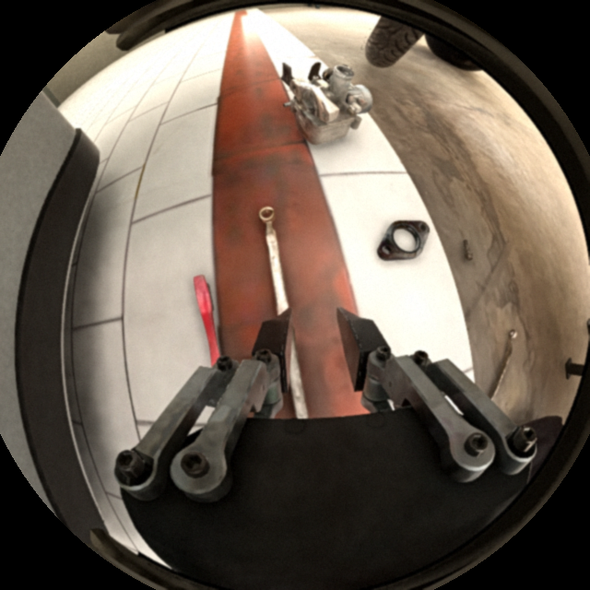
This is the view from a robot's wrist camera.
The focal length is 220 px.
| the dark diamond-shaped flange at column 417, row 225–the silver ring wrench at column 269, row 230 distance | 0.130 meters |
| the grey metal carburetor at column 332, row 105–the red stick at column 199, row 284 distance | 0.190 meters |
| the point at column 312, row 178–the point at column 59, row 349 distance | 0.271 meters |
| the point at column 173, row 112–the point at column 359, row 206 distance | 0.354 meters |
